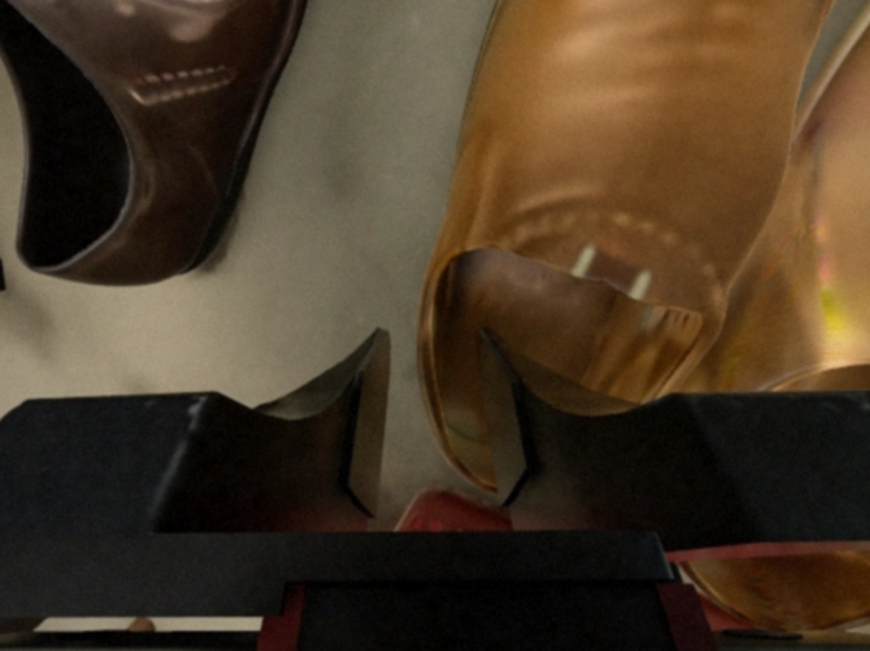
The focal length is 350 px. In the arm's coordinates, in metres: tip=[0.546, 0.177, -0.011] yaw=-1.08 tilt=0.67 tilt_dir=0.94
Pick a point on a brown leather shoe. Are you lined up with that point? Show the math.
Brown leather shoe: at (134, 95)
Going straight down, the gripper lands at: (448, 307)
Gap right in the image ≈ -0.121 m
Gap up in the image ≈ 0.092 m
Image right, in the arm's axes = (cos(yaw), sin(yaw)) = (cos(-1.08), sin(-1.08)) = (0.471, -0.882)
Image up, in the arm's axes = (-sin(yaw), cos(yaw)) = (0.882, 0.471)
Move = gap right · image right + gap up · image up = -0.121 · (0.471, -0.882) + 0.092 · (0.882, 0.471) = (0.024, 0.150) m
Goal = tip + move = (0.546, 0.177) + (0.024, 0.150) = (0.570, 0.327) m
Distance to move = √(0.024² + 0.150²) = 0.152 m
Lined up (within 0.02 m)? 0.152 ≥ 0.02, so no
